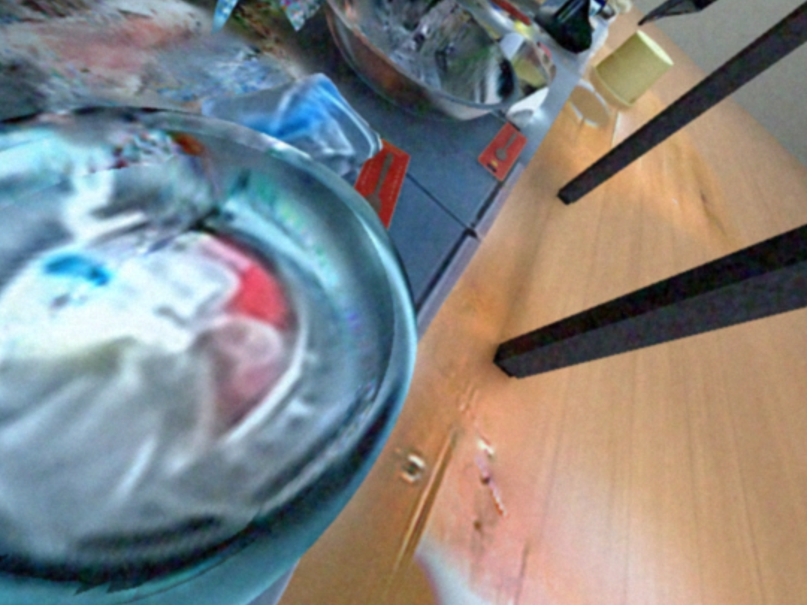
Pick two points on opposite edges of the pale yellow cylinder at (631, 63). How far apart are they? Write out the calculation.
True size ≈ 24.6 cm
Edge pixels: (617, 48), (651, 84)
Apparent size = sqrt((651 - 617)^2 + (84 - 48)^2) = 50 px
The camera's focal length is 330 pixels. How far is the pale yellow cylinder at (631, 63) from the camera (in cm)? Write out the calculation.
Distance = focal length * true size / apparent size = 330 * 24.6 / 50 = 162.4 cm
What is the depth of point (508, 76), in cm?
43.6
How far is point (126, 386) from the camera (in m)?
0.166
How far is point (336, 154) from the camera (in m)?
0.256
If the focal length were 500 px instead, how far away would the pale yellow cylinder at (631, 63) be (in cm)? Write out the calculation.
Distance = focal length * true size / apparent size = 500 * 24.6 / 50 = 246.0 cm
